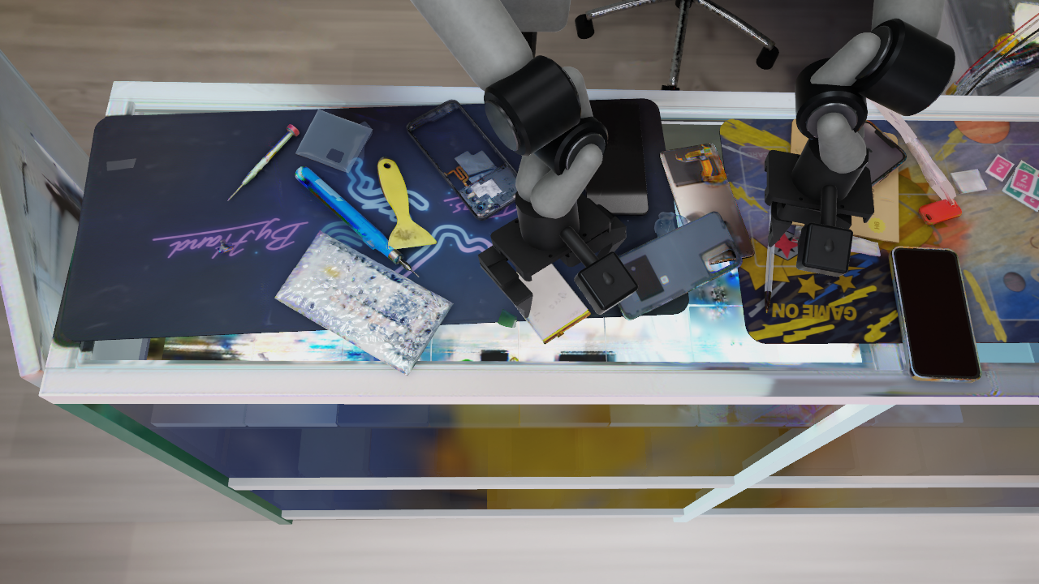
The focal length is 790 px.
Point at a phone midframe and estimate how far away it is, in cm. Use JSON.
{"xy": [489, 194], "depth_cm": 94.1}
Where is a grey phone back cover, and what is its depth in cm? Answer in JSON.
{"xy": [679, 269], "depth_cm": 90.4}
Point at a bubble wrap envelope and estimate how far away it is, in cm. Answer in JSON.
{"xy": [388, 300], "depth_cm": 87.6}
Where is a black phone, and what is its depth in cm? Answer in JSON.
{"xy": [945, 342], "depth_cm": 88.0}
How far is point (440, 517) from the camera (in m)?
1.722
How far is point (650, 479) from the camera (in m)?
1.378
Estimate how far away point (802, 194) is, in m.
0.765
